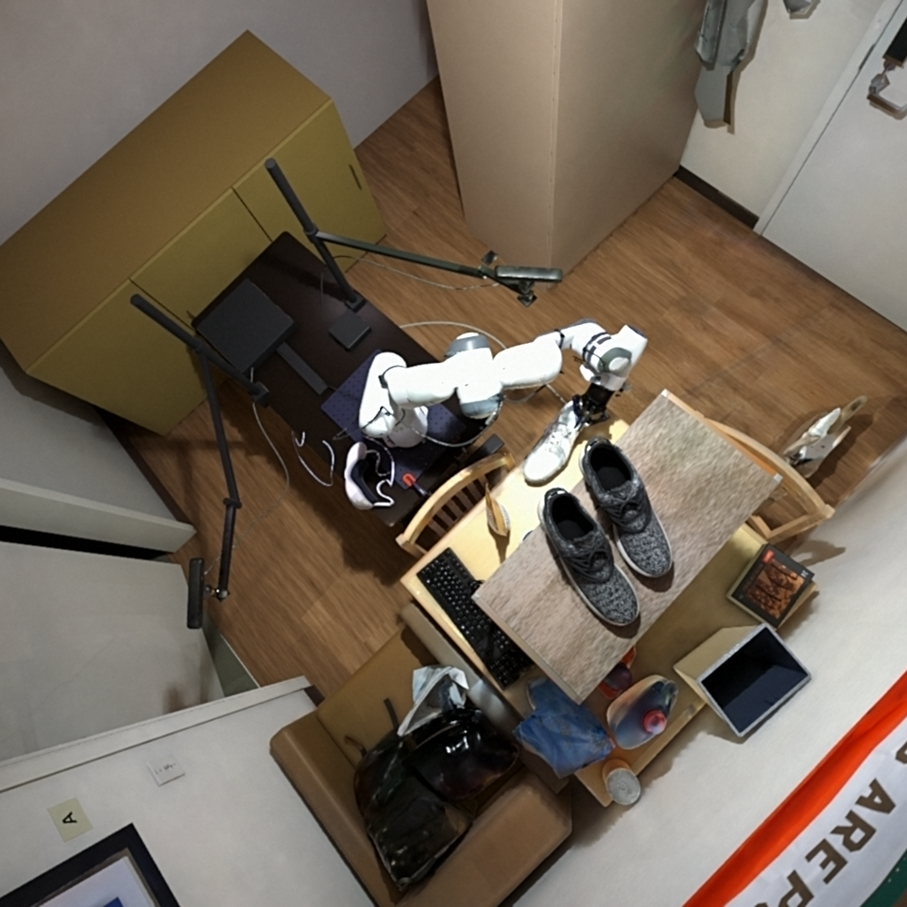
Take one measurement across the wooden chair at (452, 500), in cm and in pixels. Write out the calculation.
Real size: about 45.9 cm
Edges: (404, 549), (506, 448)
Apparent size = sqrt((506 - 404)^2 + (549 - 448)^2) = 144 px
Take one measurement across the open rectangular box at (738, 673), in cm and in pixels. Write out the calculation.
Real size: about 23.3 cm
Edges: (706, 702), (780, 638)
Apparent size = sqrt((780 - 706)^2 + (702 - 638)^2) = 98 px
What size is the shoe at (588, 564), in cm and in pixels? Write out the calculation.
Real size: about 29.8 cm
Edges: (548, 489), (621, 625)
Apparent size = sqrt((621 - 548)^2 + (625 - 489)^2) = 154 px
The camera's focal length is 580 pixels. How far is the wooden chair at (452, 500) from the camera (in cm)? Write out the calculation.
Distance from the camera = focal length * real size / apparent size = 580 * 45.9 / 144 = 184.9 cm
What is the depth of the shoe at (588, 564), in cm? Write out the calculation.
Distance from the camera = focal length * real size / apparent size = 580 * 29.8 / 154 = 112.2 cm
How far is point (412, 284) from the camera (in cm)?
304.9
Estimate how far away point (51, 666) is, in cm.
184.0
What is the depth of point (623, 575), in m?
1.164
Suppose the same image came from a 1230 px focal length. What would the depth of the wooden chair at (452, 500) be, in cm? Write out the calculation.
Distance from the camera = focal length * real size / apparent size = 1230 * 45.9 / 144 = 392.1 cm
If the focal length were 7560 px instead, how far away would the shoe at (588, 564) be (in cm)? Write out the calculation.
Distance from the camera = focal length * real size / apparent size = 7560 * 29.8 / 154 = 1462.9 cm
